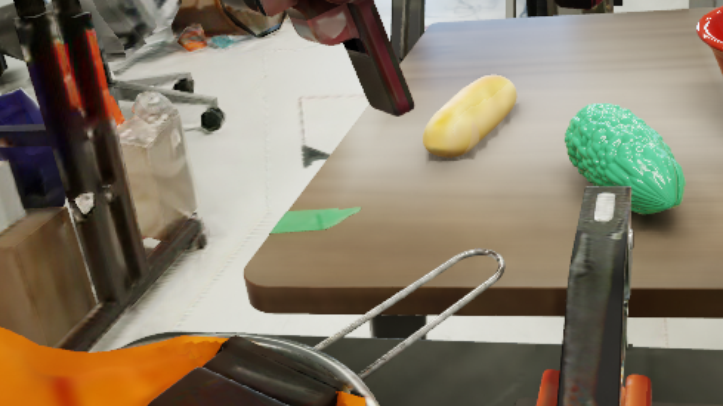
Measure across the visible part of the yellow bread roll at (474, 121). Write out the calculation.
Actual size: about 3.1 cm
Edge pixels: (452, 97), (486, 134)
Size in pixels = sqrt((486 - 452)^2 + (134 - 97)^2) = 50 px
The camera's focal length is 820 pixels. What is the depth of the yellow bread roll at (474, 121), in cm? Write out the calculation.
Depth = focal length * actual size / size in pixels = 820 * 3.1 / 50 = 50.8 cm
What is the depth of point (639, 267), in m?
0.357
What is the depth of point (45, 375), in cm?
23.6
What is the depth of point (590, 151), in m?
0.404
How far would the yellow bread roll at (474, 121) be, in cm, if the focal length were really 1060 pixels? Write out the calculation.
Depth = focal length * actual size / size in pixels = 1060 * 3.1 / 50 = 65.7 cm
